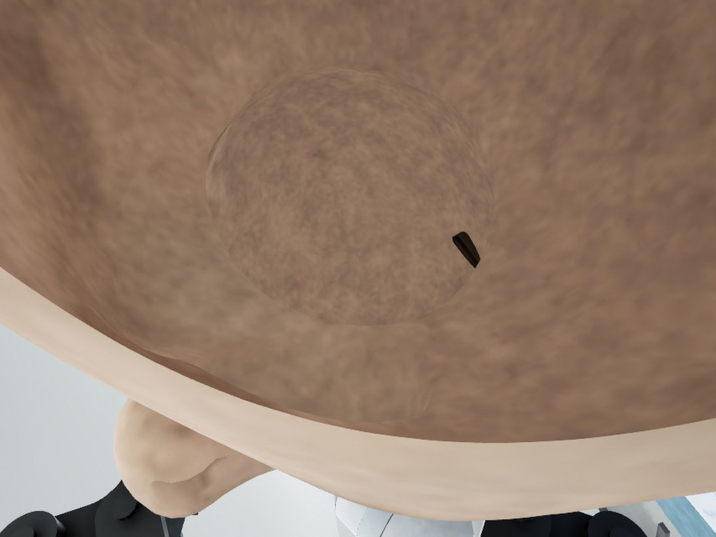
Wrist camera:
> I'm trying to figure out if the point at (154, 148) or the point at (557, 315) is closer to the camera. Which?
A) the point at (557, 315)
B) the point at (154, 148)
A) the point at (557, 315)
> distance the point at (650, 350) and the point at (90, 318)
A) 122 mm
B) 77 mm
B) 77 mm
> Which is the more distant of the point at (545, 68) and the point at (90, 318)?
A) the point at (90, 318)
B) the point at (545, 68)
B) the point at (545, 68)
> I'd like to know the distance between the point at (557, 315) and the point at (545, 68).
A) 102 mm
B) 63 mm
B) 63 mm
